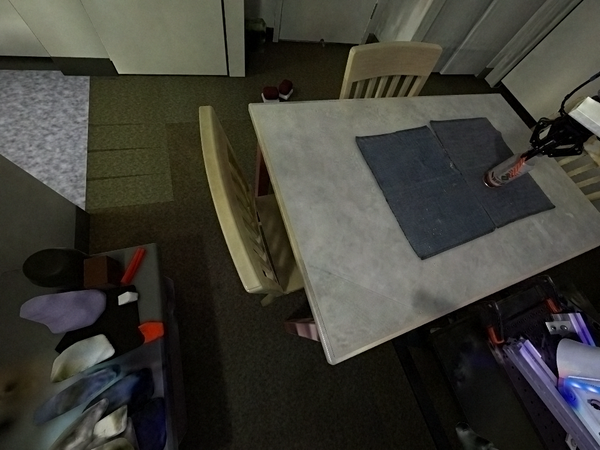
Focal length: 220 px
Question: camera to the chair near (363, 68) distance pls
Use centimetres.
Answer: 78.9

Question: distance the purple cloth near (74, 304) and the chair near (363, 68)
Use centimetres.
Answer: 114.8

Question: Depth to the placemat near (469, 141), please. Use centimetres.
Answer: 86.0

